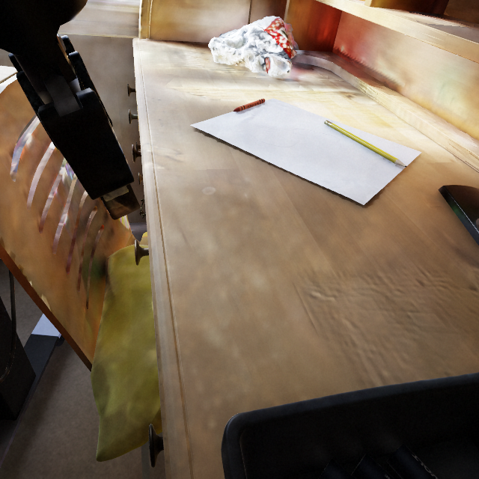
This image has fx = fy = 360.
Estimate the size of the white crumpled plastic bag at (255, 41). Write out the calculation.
True span ≈ 19.0 cm
Edge pixels: (224, 33), (296, 52)
Span in pixels = √((296 - 224)² + (52 - 33)²) = 74 px
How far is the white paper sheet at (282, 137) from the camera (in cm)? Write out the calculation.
True span ≈ 27.9 cm
Edge pixels: (220, 115), (392, 178)
Span in pixels = √((392 - 220)² + (178 - 115)²) = 183 px
Depth = focal length · true span / span in pixels = 360 · 27.9 / 183 = 54.9 cm
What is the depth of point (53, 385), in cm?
99.8
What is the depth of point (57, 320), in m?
0.456
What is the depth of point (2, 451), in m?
0.769
